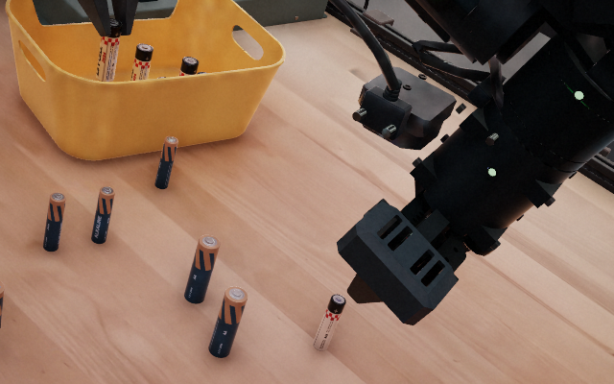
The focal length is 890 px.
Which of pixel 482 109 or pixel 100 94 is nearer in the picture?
pixel 482 109

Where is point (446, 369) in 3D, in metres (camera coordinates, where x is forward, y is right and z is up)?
(0.605, 0.095, -0.120)

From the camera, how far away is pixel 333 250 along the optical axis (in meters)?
0.677

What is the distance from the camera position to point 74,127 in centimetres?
65.2

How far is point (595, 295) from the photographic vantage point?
72.5 cm

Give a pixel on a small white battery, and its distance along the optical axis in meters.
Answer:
(319,344), 0.582 meters

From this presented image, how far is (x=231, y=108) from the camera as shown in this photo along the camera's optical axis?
2.367ft

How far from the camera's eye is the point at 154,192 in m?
0.673

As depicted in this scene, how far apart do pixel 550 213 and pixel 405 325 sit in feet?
0.809

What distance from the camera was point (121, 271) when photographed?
0.594m

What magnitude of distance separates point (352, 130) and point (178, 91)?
0.215m

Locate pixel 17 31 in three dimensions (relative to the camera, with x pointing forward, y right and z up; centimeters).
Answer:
(66.1, -21.5, 11.9)

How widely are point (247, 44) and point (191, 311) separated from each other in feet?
1.322

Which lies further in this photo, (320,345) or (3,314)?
(320,345)

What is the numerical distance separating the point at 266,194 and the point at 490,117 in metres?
0.298

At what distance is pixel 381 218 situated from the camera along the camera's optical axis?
436 mm

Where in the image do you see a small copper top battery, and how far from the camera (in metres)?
(167, 165), 0.665 metres

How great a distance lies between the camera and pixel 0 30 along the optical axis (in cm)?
80.1

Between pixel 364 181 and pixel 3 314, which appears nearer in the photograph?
pixel 3 314
